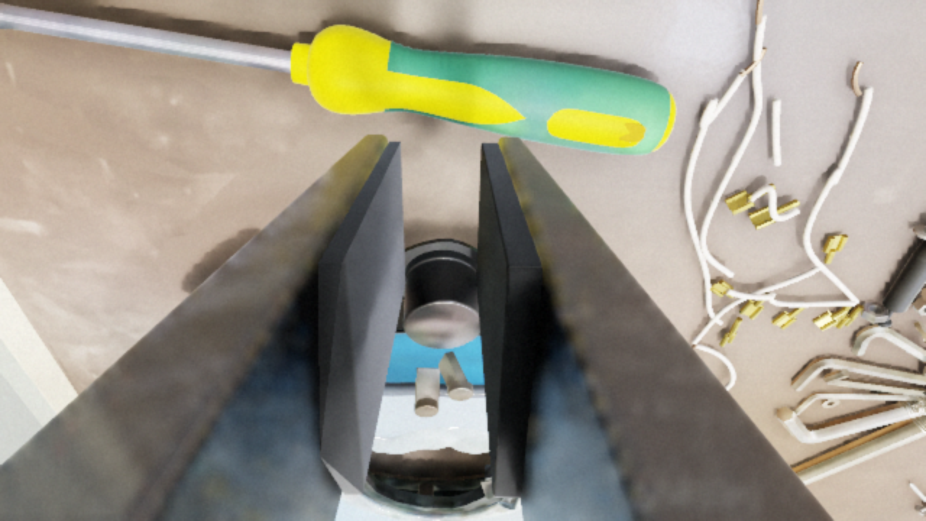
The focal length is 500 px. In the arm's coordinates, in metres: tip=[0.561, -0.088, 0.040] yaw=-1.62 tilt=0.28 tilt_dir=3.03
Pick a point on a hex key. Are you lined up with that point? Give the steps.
Hex key: at (873, 371)
Where the gripper would land: (452, 88)
Error right in the image ≈ 0.218 m
Error up in the image ≈ -0.150 m
Image right, in the arm's axes = (cos(yaw), sin(yaw)) = (cos(-1.62), sin(-1.62)) = (-0.049, -0.999)
Image up, in the arm's axes = (-sin(yaw), cos(yaw)) = (0.999, -0.049)
Move = error right * image right + error up * image up = 0.218 * (-0.049, -0.999) + (-0.150) * (0.999, -0.049) = (-0.161, -0.210) m
New position = tip + move = (0.561, -0.088) + (-0.161, -0.210) = (0.400, -0.298) m
Distance to move = sqrt((-0.161)^2 + (-0.210)^2) = 0.265 m
Lined up (within 0.02 m)? 0.265 >= 0.02, so no
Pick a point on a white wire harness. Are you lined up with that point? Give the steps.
White wire harness: at (838, 319)
Where the gripper would land: (452, 88)
Error right in the image ≈ 0.183 m
Error up in the image ≈ -0.116 m
Image right, in the arm's axes = (cos(yaw), sin(yaw)) = (cos(-1.62), sin(-1.62)) = (-0.049, -0.999)
Image up, in the arm's axes = (-sin(yaw), cos(yaw)) = (0.999, -0.049)
Move = error right * image right + error up * image up = 0.183 * (-0.049, -0.999) + (-0.116) * (0.999, -0.049) = (-0.125, -0.177) m
New position = tip + move = (0.561, -0.088) + (-0.125, -0.177) = (0.436, -0.265) m
Distance to move = sqrt((-0.125)^2 + (-0.177)^2) = 0.217 m
Lined up (within 0.02 m)? 0.217 >= 0.02, so no
